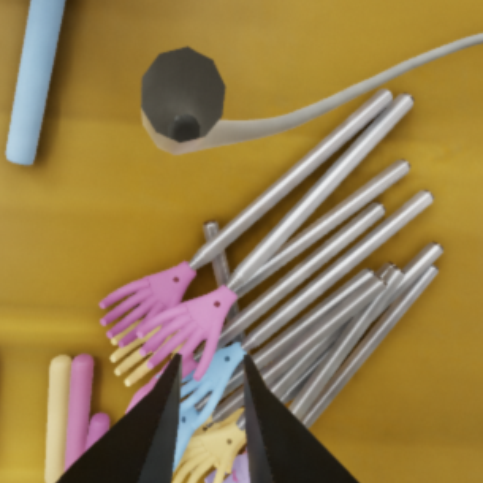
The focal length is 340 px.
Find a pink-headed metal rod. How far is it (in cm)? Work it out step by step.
Location: (173, 287)
Edge pixels: (136, 305), (392, 97)
Apparent size = √((392 − 136)² + (305 − 97)²) = 330 px
Actual size ≈ 17.9 cm
Depth = focal length × actual size / apparent size = 340 × 17.9 / 330 = 18.4 cm
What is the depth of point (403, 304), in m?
0.21
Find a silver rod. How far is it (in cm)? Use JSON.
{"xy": [339, 243], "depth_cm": 19.1}
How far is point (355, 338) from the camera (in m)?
0.20
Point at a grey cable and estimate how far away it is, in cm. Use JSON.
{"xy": [173, 75], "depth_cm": 1.9}
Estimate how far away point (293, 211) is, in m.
0.18
